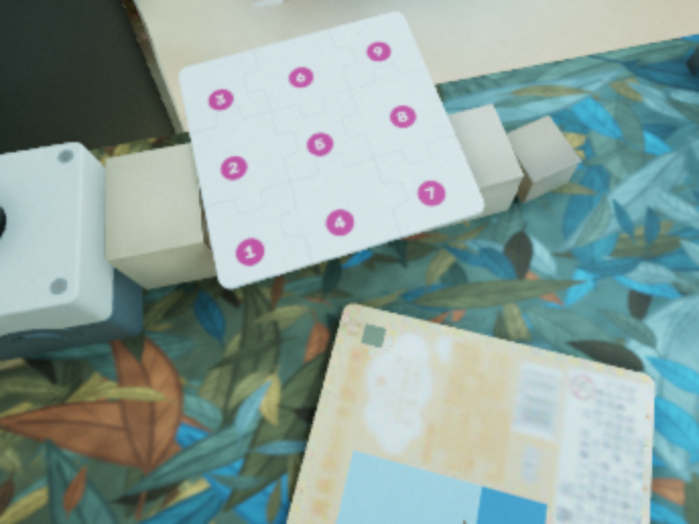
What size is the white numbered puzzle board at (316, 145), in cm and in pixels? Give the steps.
True span ≈ 11.9 cm
Edge pixels: (199, 181), (444, 107)
Span in pixels = sqrt((444 - 199)^2 + (181 - 107)^2) = 256 px
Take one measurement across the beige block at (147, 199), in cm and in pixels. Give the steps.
True span ≈ 6.8 cm
Edge pixels: (139, 152), (164, 286)
Span in pixels = sqrt((164 - 139)^2 + (286 - 152)^2) = 136 px
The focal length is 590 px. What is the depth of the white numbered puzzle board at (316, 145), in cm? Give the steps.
Depth = focal length * true span / span in pixels = 590 * 11.9 / 256 = 27.4 cm
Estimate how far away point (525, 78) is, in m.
0.347
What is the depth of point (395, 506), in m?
0.249
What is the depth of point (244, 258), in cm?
25.1
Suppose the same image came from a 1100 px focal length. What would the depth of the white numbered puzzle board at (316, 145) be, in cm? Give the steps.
Depth = focal length * true span / span in pixels = 1100 * 11.9 / 256 = 51.1 cm
